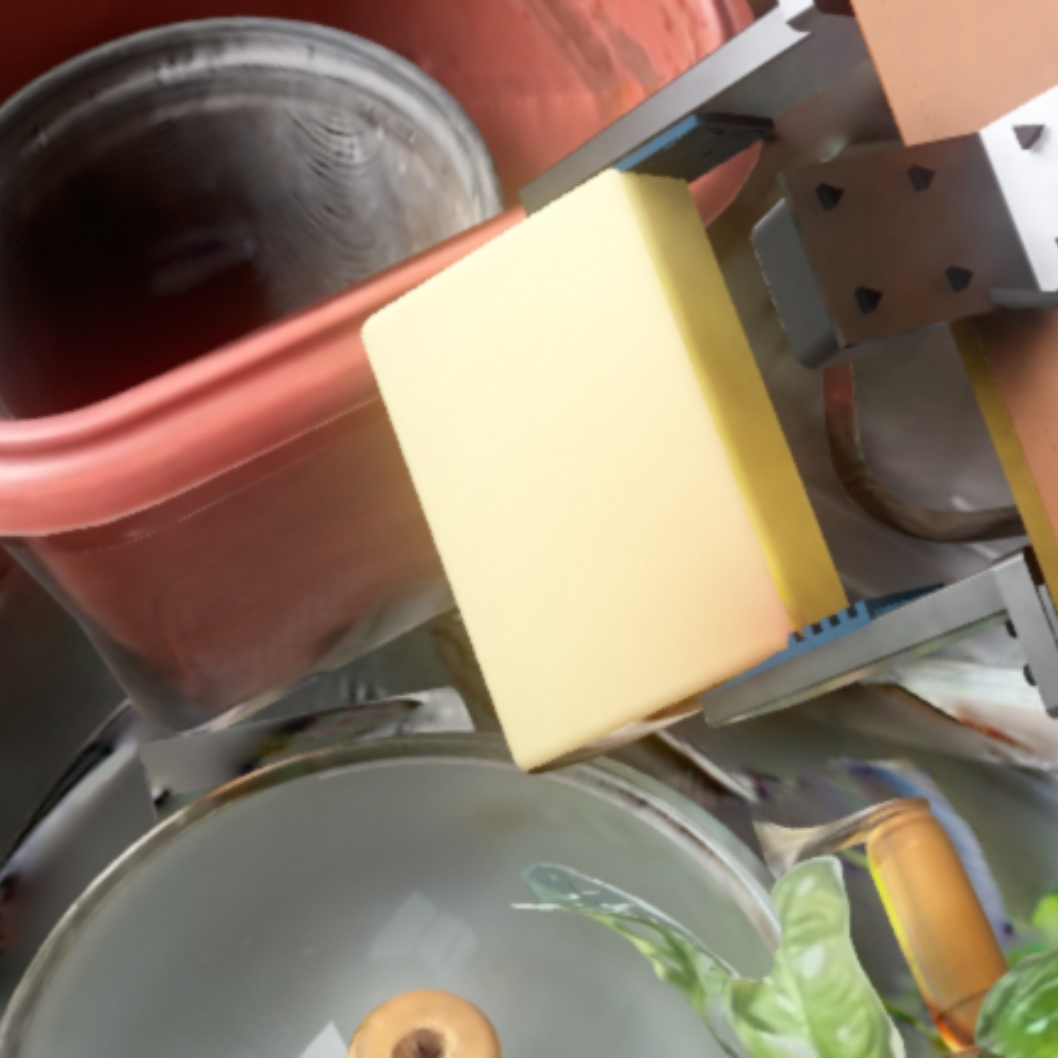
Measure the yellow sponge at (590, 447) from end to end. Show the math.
Actual size: about 9.2 cm
Edges: (507, 230), (693, 712)
Size in the image = sqrt((693 - 507)^2 + (712 - 230)^2) = 517 px
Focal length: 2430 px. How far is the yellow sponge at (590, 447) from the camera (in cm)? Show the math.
Depth = focal length * actual size / size in the image = 2430 * 9.2 / 517 = 43.2 cm
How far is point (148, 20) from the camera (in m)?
0.67
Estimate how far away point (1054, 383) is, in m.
0.36
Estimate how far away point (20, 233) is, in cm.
65.3
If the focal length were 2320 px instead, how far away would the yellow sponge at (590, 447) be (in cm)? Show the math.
Depth = focal length * actual size / size in the image = 2320 * 9.2 / 517 = 41.3 cm
